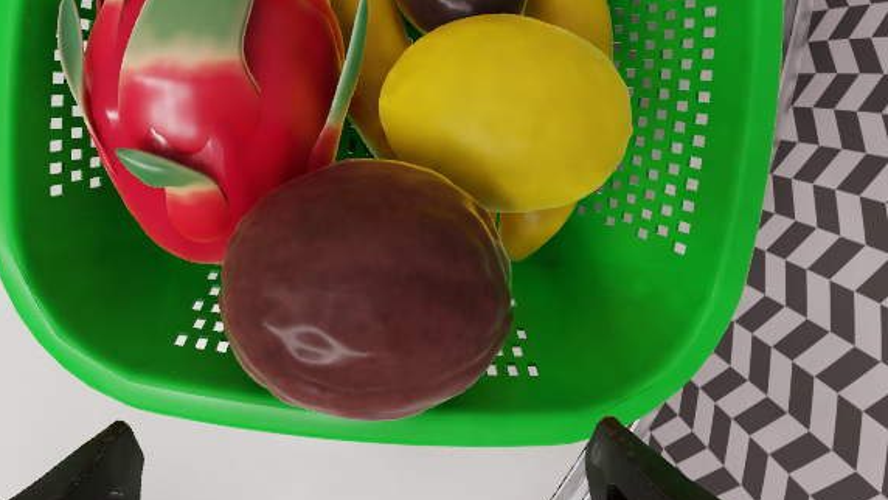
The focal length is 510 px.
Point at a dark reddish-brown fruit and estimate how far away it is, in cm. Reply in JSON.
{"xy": [350, 256], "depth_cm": 10.9}
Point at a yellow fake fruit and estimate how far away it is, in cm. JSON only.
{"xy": [486, 114], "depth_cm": 13.4}
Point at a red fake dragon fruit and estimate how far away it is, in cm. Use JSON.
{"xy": [255, 45], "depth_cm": 13.3}
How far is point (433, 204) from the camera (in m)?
0.12
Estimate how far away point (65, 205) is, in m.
0.16
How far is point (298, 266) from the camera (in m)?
0.11
